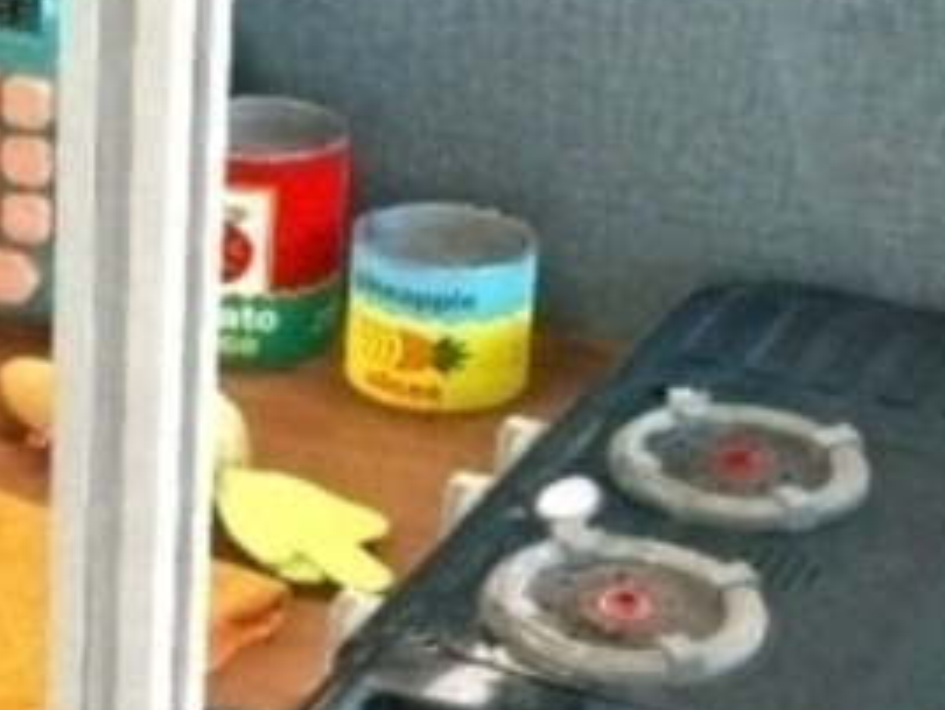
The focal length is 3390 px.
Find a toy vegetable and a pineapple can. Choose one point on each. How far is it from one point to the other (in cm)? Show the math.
Toy vegetable: pixel (257, 508), depth ≈ 111.4 cm
Pineapple can: pixel (446, 267), depth ≈ 120.8 cm
Offset in the image plane ≈ 10.5 cm
Depth offset = 120.8 − 111.4 = 9.4 cm
Straight-line distance = √(offset in the image plane² + depth offset²) = √(10.5² + 9.4²) = 14.1 cm
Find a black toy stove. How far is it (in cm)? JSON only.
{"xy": [792, 673], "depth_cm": 98.2}
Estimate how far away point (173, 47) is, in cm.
50.8
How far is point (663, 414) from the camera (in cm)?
112.1
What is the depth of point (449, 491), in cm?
110.3
